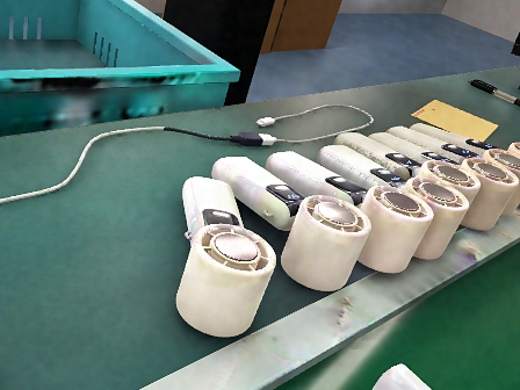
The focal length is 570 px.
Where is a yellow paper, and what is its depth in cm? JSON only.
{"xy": [442, 115], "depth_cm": 85.0}
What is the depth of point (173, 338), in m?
0.37
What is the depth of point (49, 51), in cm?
93.1
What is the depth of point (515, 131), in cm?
86.9
